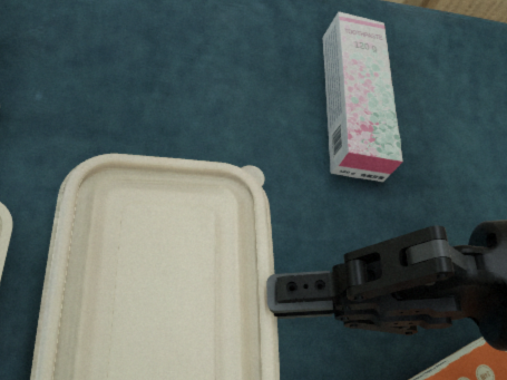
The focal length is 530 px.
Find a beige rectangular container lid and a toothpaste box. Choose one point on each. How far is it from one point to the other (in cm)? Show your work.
Beige rectangular container lid: at (157, 270), depth ≈ 30.2 cm
Toothpaste box: at (347, 80), depth ≈ 55.0 cm
Gap across the image ≈ 21.0 cm
Depth gap = 55.0 − 30.2 = 24.8 cm
Straight-line distance = √(gap across the image² + depth gap²) = √(21.0² + 24.8²) = 32.5 cm
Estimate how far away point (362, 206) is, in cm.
53.5
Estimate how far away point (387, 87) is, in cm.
56.3
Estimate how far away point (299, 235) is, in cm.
49.8
